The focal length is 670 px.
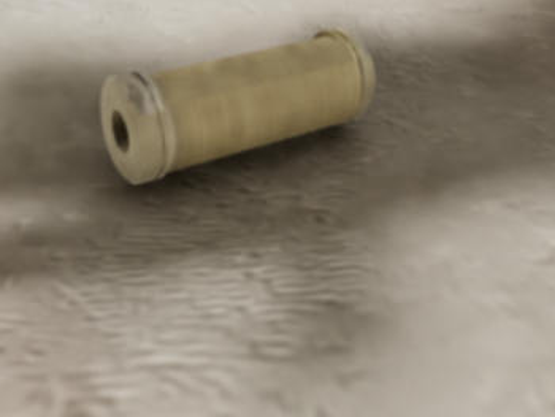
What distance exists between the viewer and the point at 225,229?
0.111 meters

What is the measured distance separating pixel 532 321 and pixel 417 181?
3.7 centimetres

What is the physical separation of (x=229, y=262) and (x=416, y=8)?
12.0 centimetres

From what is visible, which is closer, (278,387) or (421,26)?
(278,387)

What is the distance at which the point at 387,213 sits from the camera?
11.5 cm

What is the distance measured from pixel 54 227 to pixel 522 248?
73mm

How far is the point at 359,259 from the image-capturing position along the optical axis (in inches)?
4.10

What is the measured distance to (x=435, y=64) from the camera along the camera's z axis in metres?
0.166

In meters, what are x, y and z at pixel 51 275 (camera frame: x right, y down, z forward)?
(-0.032, 0.010, 0.095)

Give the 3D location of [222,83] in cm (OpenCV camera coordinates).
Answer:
(-0.9, -2.1, 11.3)

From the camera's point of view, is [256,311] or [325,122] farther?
[325,122]

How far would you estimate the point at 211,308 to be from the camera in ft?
0.302

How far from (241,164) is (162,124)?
2.6 cm

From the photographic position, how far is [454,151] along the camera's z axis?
133 mm

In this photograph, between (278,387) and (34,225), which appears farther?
(34,225)

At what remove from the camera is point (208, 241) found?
0.352 ft

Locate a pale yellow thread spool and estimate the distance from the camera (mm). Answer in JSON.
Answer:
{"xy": [257, 92], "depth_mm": 116}

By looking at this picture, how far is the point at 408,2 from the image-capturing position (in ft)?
0.640
